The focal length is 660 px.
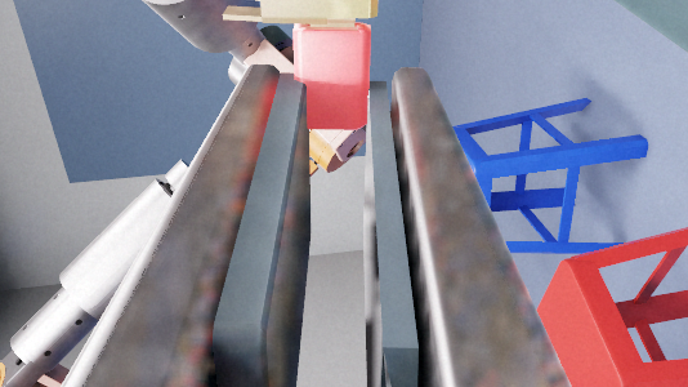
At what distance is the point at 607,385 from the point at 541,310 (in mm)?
259

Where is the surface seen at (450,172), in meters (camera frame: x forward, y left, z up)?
(0.052, -0.008, 0.002)

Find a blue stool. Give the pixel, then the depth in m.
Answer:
[513, 165], 1.693 m

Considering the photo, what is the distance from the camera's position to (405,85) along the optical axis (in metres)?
0.07

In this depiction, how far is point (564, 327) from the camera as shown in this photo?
125.0 centimetres

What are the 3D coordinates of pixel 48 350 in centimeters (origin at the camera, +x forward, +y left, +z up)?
(53.8, 23.9, -12.7)

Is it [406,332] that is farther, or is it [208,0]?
[208,0]

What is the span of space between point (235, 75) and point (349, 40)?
0.52 meters

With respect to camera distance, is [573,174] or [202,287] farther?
[573,174]

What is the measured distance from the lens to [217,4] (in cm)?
40.7

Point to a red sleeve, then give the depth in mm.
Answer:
(334, 103), 71 mm

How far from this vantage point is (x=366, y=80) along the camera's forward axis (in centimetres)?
7.1

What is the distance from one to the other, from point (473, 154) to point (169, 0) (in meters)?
1.42

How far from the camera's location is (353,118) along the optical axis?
7.2 centimetres

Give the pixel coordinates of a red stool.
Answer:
(602,341)

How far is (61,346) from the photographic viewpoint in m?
0.54

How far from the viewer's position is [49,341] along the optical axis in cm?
53.6

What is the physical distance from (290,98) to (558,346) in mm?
1328

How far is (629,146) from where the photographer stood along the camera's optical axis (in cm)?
169.4

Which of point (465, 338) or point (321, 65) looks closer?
point (465, 338)
